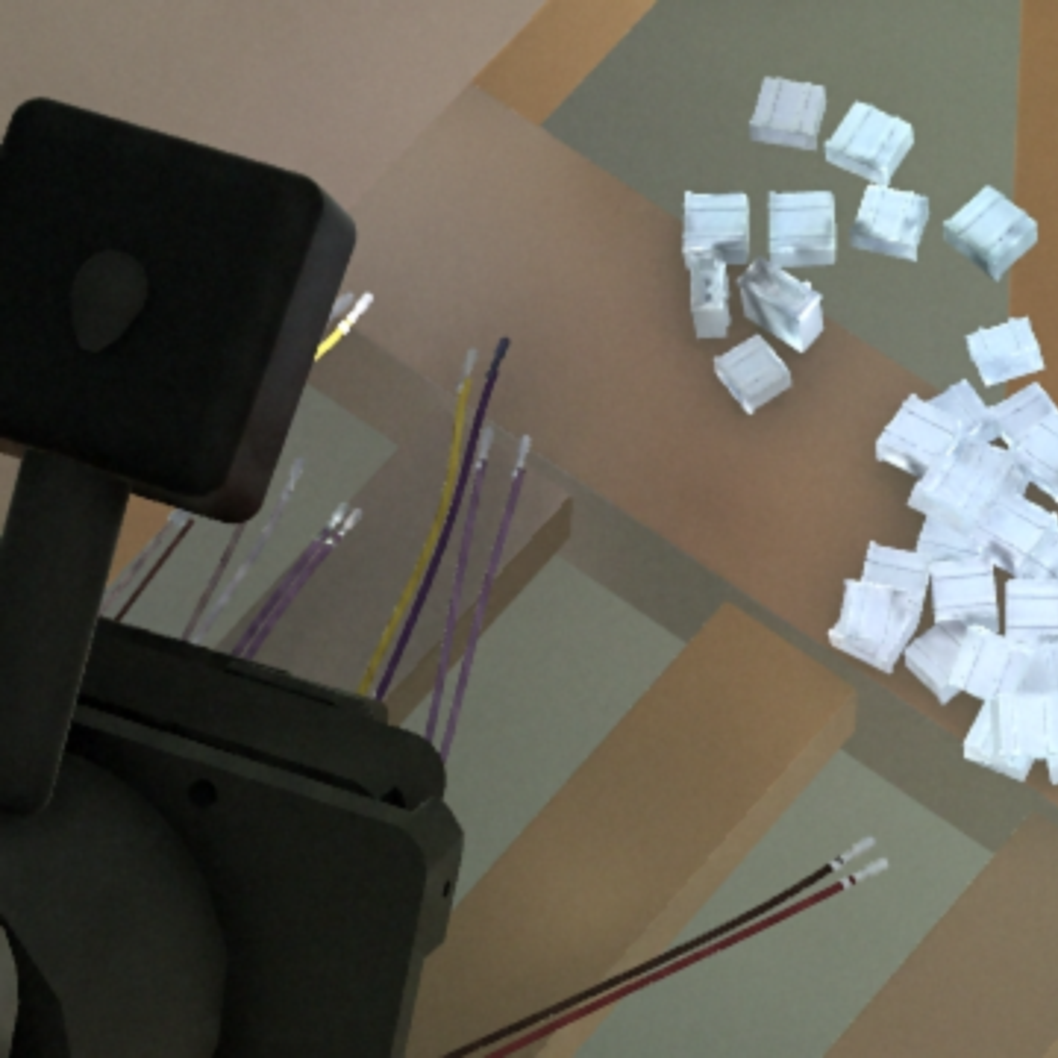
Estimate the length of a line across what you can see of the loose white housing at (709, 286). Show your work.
Physical span ≈ 1.3 cm
Edge pixels: (709, 250), (709, 337)
Span in pixels = 337 - 250 = 87 px
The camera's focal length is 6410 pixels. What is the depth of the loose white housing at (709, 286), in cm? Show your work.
Distance = focal length * physical span / span in pixels = 6410 * 1.3 / 87 = 95.8 cm
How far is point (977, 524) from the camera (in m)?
0.93
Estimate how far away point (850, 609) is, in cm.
91.8
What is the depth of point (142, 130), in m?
0.78
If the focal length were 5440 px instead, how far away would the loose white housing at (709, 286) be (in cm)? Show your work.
Distance = focal length * physical span / span in pixels = 5440 * 1.3 / 87 = 81.3 cm
